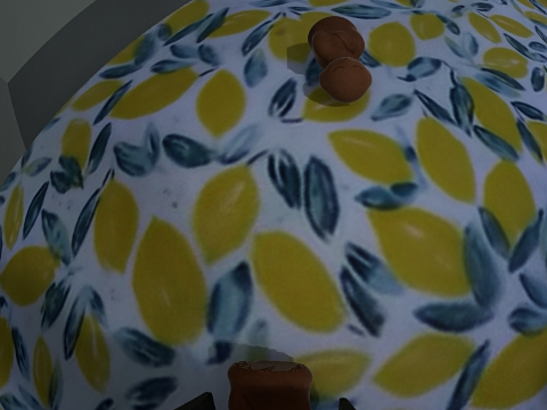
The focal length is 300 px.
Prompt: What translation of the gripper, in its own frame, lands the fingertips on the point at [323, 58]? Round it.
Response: 0.02m right, 0.18m up and 0.08m forward

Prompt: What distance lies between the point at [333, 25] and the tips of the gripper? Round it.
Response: roughly 0.22m

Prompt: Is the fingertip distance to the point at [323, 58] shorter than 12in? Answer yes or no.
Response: yes

